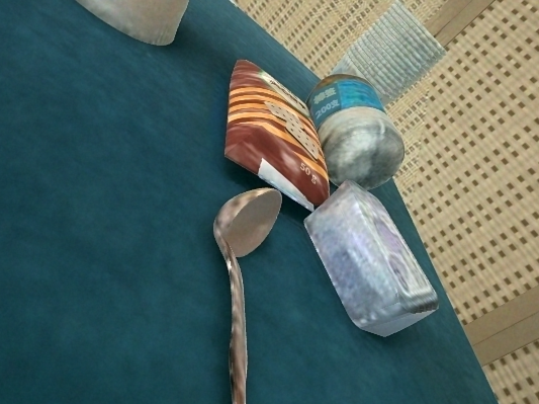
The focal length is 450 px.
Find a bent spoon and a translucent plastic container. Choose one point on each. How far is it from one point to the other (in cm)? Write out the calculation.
Bent spoon: pixel (250, 207), depth ≈ 24.9 cm
Translucent plastic container: pixel (396, 288), depth ≈ 25.2 cm
Offset in the image plane ≈ 9.3 cm
Depth offset = 25.2 − 24.9 = 0.3 cm
Distance = √(offset in the image plane² + depth offset²) = √(9.3² + 0.3²) = 9.3 cm
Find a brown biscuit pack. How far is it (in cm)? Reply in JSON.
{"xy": [275, 120], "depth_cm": 31.0}
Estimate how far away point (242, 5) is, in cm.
107.5
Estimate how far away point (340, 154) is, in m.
0.382
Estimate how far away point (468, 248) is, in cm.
78.3
